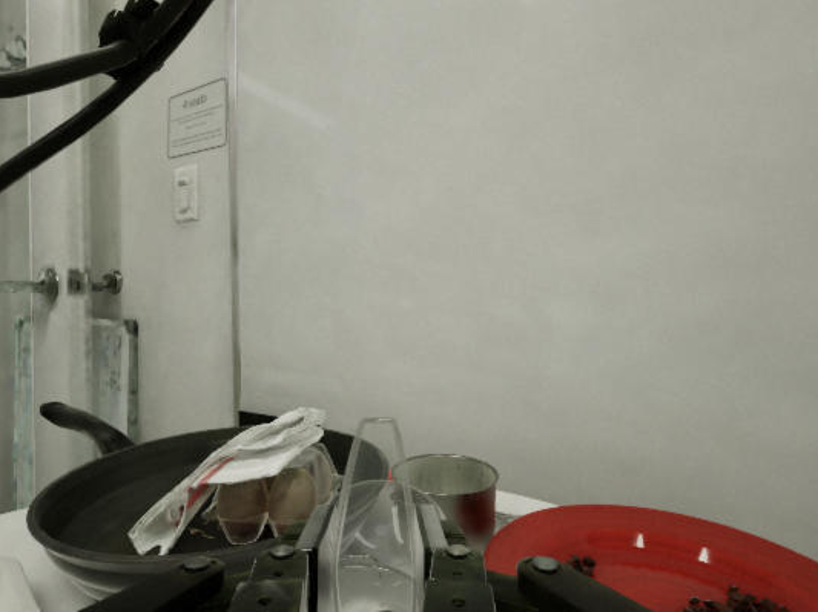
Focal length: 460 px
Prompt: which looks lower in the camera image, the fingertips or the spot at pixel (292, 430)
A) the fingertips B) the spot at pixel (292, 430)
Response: A)

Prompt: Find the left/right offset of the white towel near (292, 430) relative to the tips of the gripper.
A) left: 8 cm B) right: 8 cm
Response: A)

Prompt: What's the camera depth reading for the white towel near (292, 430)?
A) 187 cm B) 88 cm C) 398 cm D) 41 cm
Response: D)

